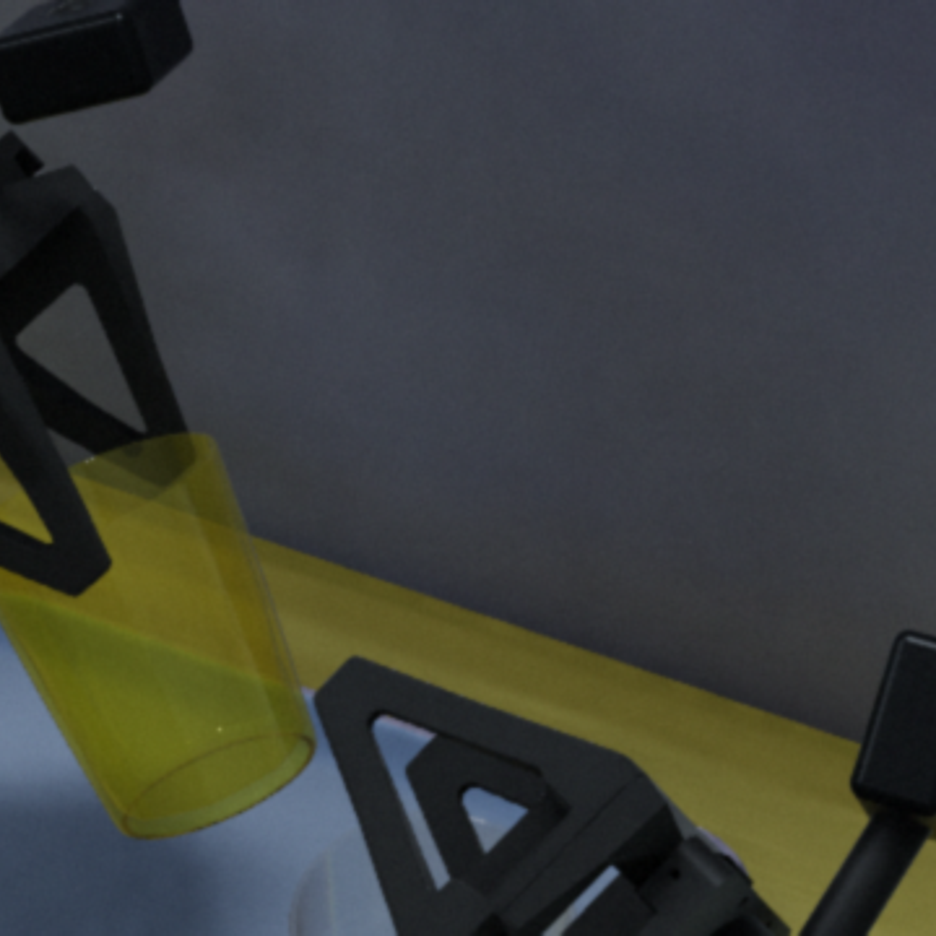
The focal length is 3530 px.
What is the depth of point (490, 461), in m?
1.180
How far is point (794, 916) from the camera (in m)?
1.143
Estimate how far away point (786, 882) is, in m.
1.153
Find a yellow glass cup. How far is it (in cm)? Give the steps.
Position in the image: (172, 705)
Opposite edges: (41, 696), (267, 583)
Span in the image = sqrt((267 - 41)^2 + (696 - 583)^2) = 253 px
Physical span ≈ 6.8 cm
Depth = focal length * physical span / span in the image = 3530 * 6.8 / 253 = 94.9 cm
